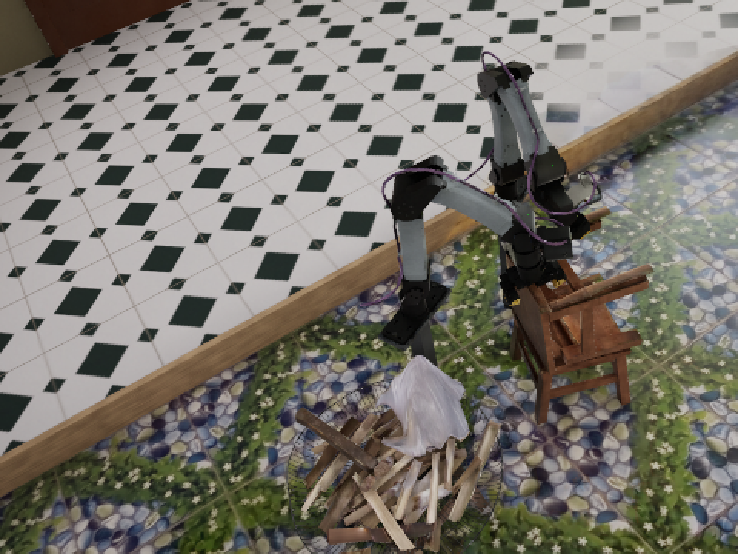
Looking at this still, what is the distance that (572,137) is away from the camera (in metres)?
2.60

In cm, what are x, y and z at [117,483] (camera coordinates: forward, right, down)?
(211.3, -73.4, 60.5)

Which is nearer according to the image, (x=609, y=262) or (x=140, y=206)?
(x=609, y=262)

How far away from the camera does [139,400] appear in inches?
86.96

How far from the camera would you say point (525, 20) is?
3221 millimetres

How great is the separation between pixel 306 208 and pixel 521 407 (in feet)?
3.51

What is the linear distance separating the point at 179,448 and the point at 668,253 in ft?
5.49

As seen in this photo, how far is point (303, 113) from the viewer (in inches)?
119.04

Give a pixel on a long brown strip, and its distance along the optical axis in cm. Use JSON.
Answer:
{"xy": [345, 496], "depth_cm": 163.1}

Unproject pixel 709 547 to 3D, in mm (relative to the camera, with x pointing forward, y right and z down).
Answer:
(1681, 818, 648)

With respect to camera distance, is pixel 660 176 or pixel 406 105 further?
pixel 406 105

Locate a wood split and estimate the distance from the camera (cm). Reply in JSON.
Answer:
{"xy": [457, 514], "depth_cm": 156.3}

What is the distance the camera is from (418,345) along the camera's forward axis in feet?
5.94

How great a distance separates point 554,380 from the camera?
2.07 meters

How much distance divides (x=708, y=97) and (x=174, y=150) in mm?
2197

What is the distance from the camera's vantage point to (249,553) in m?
1.89

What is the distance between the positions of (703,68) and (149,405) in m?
2.38

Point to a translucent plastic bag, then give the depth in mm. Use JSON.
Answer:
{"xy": [415, 407], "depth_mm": 1647}

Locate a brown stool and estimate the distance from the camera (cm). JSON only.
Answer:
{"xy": [618, 363], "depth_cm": 185.2}

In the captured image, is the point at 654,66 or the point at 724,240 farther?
the point at 654,66

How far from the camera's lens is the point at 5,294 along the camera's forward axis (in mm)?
2569
